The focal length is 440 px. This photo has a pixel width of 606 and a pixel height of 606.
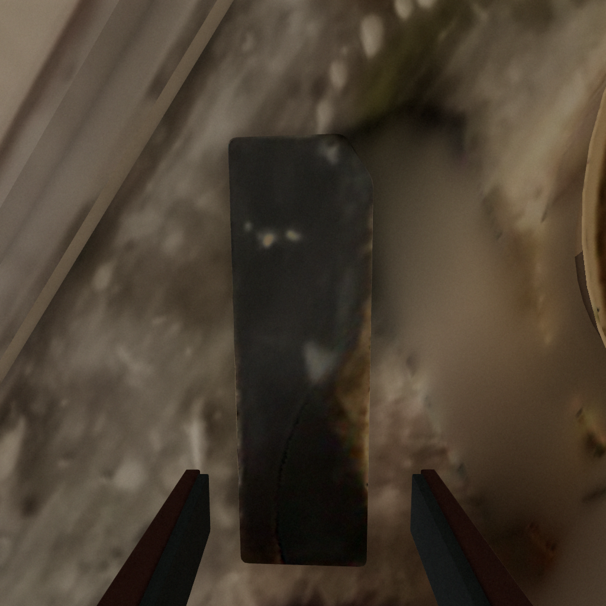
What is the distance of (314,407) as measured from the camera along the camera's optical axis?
153 mm

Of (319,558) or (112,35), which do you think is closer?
(112,35)

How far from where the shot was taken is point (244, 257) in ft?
0.47

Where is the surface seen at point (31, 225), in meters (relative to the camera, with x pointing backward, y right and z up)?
(-0.136, -0.084, 0.024)

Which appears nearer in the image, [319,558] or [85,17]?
[85,17]

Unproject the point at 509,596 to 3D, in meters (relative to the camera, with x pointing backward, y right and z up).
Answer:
(-0.087, 0.041, -0.058)

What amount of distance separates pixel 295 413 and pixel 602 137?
4.62 inches

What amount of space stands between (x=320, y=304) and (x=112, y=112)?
0.286 ft

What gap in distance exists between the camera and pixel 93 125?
5.20 inches

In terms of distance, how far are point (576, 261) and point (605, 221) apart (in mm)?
46

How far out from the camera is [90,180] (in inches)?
5.33

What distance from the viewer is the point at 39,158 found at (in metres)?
0.13

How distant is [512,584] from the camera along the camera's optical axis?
0.09 m

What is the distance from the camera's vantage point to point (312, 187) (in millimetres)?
142

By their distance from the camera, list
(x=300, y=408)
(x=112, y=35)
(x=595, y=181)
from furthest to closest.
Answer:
(x=300, y=408)
(x=112, y=35)
(x=595, y=181)

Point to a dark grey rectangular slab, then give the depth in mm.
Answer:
(314,491), 157 mm

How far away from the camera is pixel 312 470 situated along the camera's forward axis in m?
0.16

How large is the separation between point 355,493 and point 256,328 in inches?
2.75
